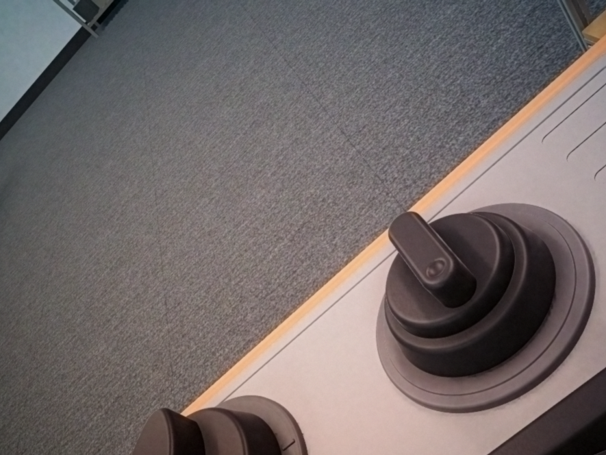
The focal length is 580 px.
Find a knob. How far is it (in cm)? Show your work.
Position in the image: (444, 316)
Edge pixels: (384, 293), (553, 295)
Apparent span = sqrt((553 - 384)^2 + (295 - 293)^2) = 169 px
Actual span: about 3.2 cm
Depth = focal length * actual span / apparent span = 580 * 3.2 / 169 = 11.0 cm
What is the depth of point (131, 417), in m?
1.268
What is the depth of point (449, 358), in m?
0.109
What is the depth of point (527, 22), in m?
1.084
